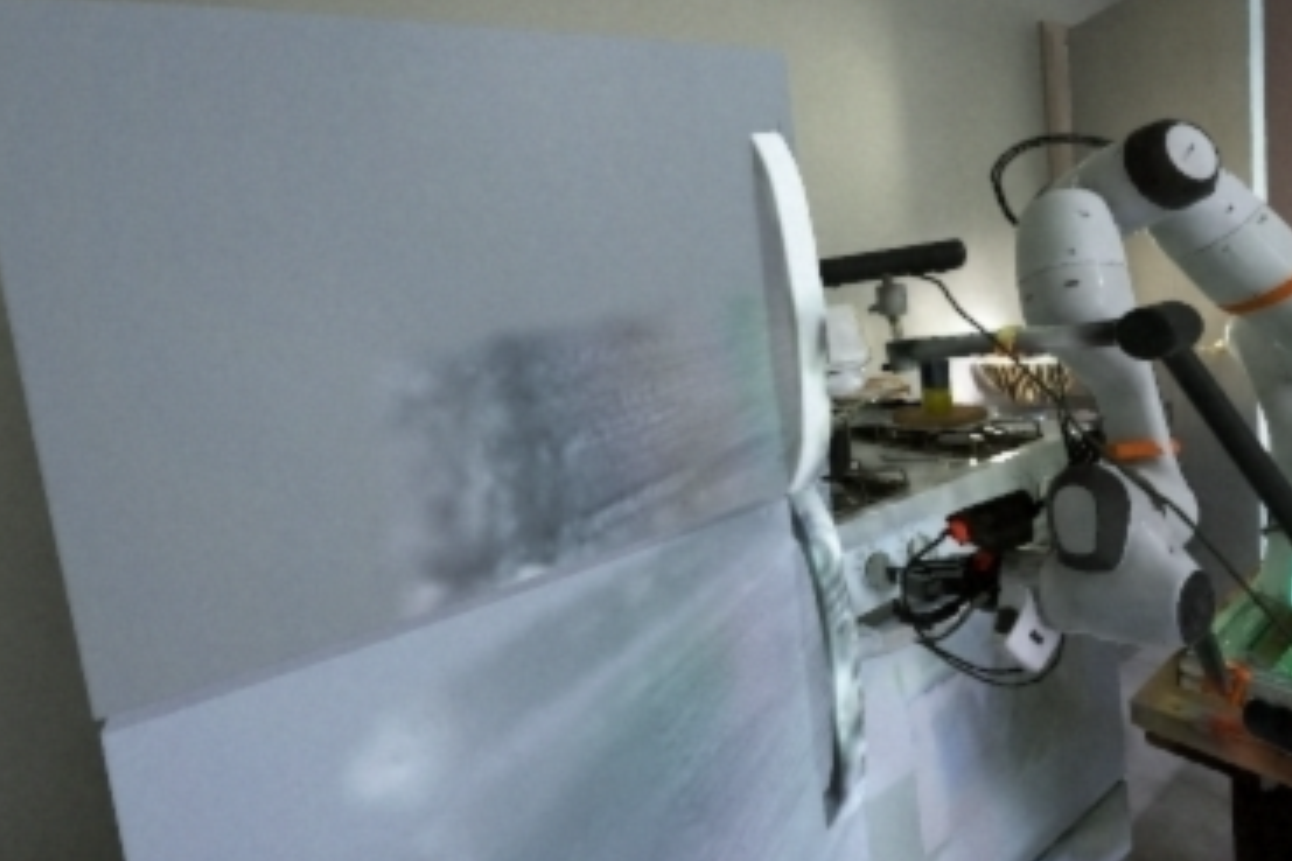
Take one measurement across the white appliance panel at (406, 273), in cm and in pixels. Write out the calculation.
Actual size ≈ 67.9 cm
Edge pixels: (18, 355), (805, 189)
Size in pixels = √((805 − 18)² + (355 − 189)²) = 804 px
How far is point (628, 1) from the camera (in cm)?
165.0
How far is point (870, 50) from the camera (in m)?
2.10
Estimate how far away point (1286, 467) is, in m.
0.85
